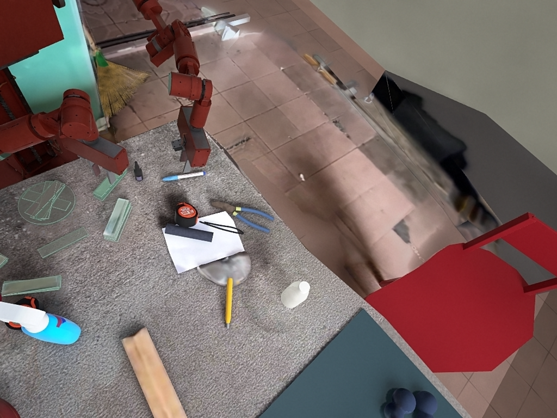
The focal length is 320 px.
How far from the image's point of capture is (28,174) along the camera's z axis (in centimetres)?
145.6

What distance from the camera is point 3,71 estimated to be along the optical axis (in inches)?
42.83

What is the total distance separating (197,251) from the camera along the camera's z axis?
97.6 cm

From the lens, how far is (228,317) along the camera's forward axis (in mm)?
898

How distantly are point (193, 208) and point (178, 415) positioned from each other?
1.783 feet

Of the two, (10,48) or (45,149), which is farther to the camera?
(45,149)

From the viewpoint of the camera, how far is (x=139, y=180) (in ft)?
3.391

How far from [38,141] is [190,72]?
367 millimetres

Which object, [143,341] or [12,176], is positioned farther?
[12,176]

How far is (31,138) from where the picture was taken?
686mm

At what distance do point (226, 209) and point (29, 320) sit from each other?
0.584m

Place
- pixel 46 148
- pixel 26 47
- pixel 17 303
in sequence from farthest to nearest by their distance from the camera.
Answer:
pixel 46 148, pixel 26 47, pixel 17 303

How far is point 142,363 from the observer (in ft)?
2.605

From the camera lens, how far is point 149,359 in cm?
80.1

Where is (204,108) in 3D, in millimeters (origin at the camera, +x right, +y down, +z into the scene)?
(-187, -255, 821)

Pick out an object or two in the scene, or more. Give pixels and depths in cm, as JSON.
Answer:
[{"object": "wooden block", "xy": [151, 373], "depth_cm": 78.9}, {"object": "tape measure", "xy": [191, 215], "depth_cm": 96.1}, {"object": "clear glass strips", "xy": [39, 203], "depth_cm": 90.0}, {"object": "blue handled pliers", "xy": [222, 206], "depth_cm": 105.7}, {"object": "small whitish bottle", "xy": [292, 300], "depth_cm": 89.8}]

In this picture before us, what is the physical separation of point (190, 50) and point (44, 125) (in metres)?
0.378

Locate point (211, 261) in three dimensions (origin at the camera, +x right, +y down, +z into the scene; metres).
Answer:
(-0.201, 0.158, 0.974)
